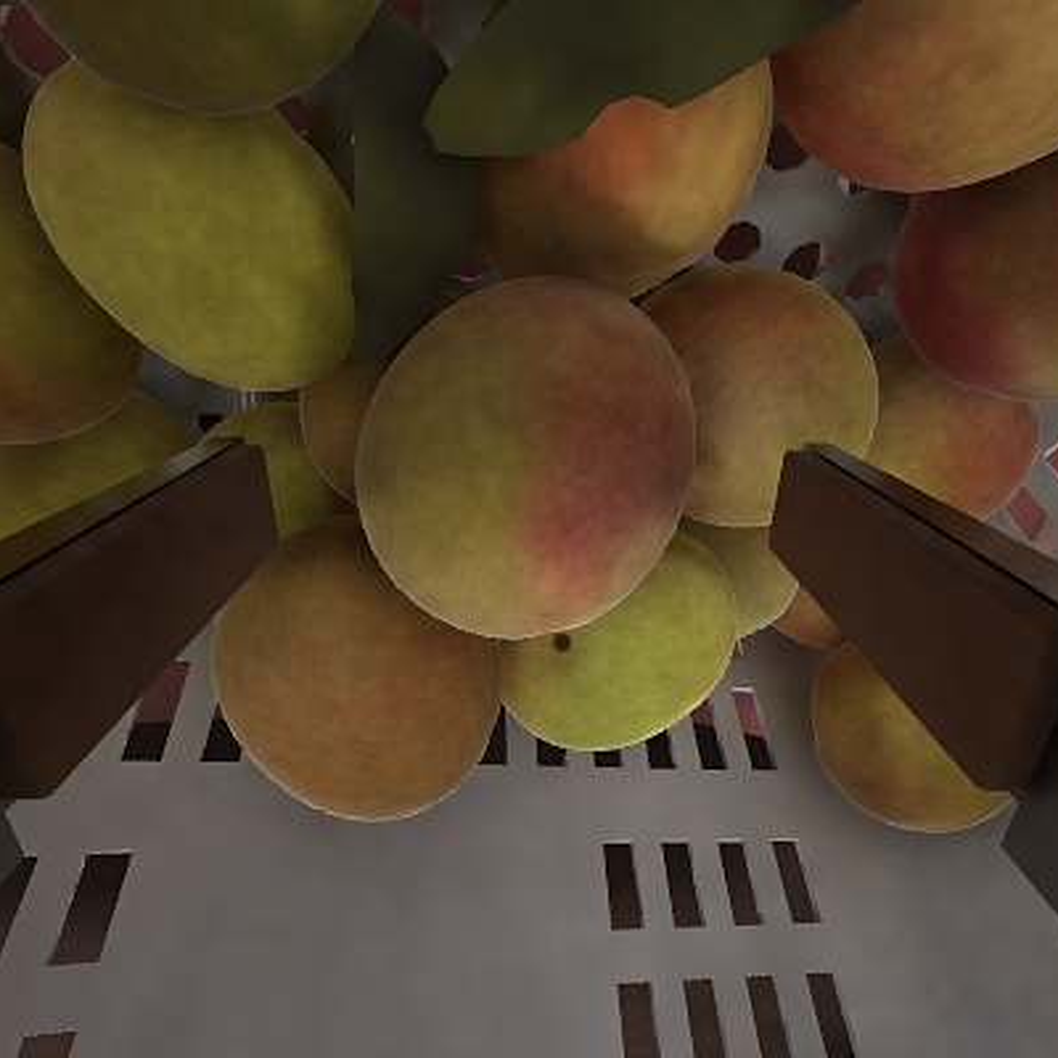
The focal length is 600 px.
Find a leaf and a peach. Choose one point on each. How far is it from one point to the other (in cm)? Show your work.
Leaf: pixel (406, 162), depth ≈ 8.7 cm
Peach: pixel (167, 252), depth ≈ 8.4 cm
Gap across the image ≈ 3.6 cm
Depth gap = 8.7 − 8.4 = 0.3 cm
Total distance = √(gap across the image² + depth gap²) = √(3.6² + 0.3²) = 3.6 cm
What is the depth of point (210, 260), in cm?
8.6
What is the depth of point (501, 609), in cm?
8.6
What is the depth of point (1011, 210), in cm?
9.6
